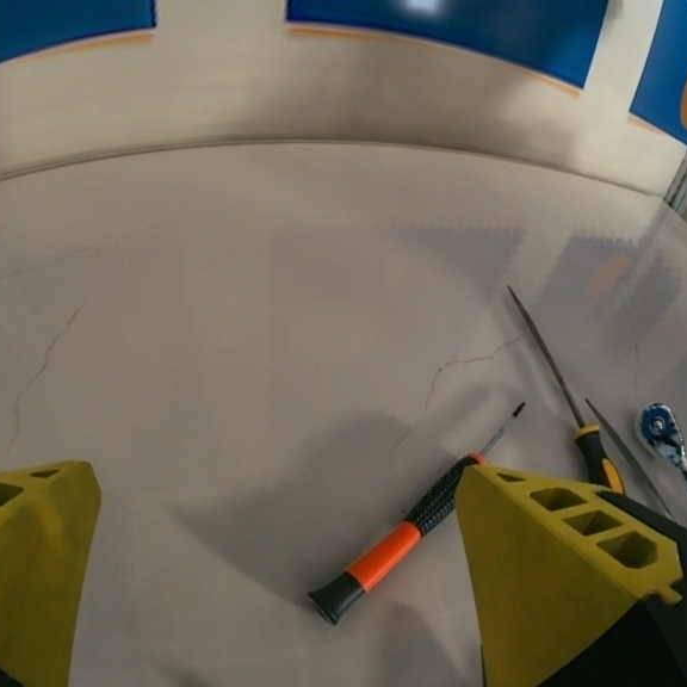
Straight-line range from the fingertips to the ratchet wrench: 9.1 inches.
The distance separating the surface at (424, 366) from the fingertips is 5.2 inches.
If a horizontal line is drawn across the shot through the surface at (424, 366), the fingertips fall below it.
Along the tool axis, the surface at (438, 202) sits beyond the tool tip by 10.9 inches.
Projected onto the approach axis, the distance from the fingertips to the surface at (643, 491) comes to 1.1 inches.
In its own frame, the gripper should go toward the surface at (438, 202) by 5.5 inches to the right and 1.9 inches up.
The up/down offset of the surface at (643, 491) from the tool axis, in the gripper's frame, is 2.8 inches down.
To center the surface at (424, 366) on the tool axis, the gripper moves 3.0 inches to the right and 1.0 inches down.
